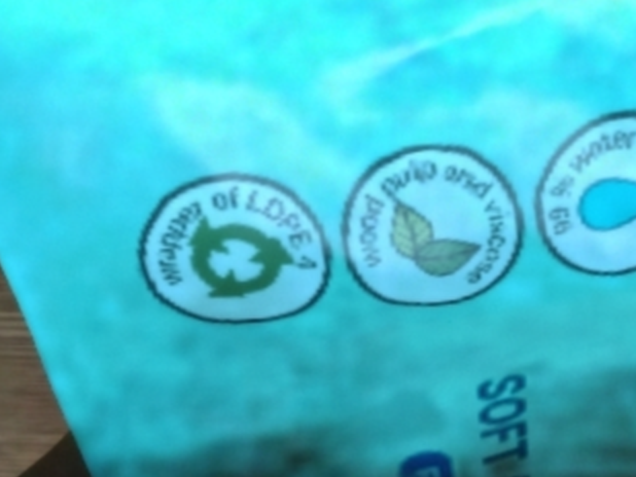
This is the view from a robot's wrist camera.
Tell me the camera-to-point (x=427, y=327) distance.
~13.0 centimetres

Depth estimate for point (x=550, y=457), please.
~15.0 centimetres

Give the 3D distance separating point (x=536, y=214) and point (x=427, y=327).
~1.3 centimetres

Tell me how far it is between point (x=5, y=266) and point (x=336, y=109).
~2.6 centimetres

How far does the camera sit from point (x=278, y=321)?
~12.7 centimetres

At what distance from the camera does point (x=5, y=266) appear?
~12.1 centimetres

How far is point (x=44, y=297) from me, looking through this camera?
~12.3 centimetres

